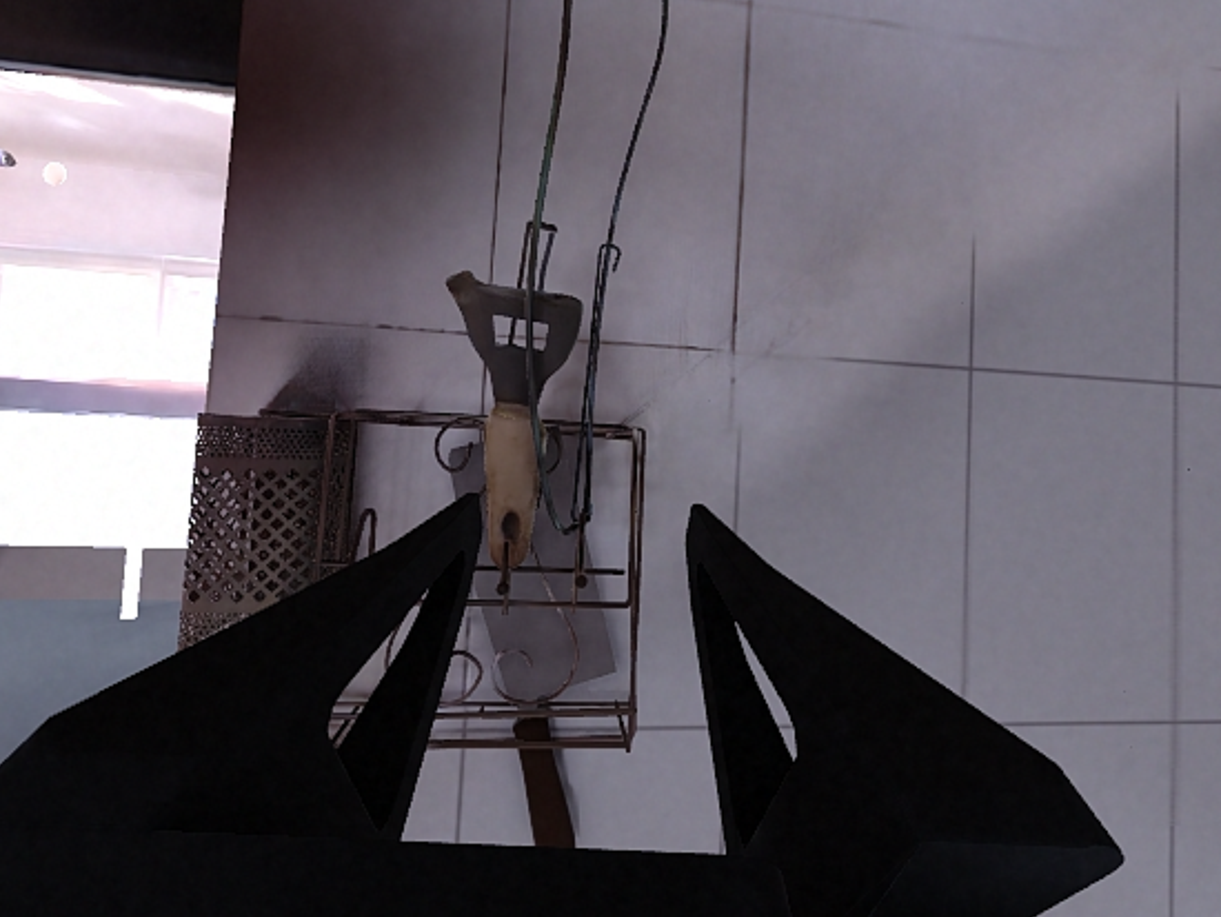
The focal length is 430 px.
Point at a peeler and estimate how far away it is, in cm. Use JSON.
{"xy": [487, 303], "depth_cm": 19.5}
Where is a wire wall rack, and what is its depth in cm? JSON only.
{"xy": [582, 582], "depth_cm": 20.5}
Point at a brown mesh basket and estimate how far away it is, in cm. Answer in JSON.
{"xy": [192, 605], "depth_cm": 25.1}
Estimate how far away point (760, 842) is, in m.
0.066
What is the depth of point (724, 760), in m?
0.082
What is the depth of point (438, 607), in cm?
9.7
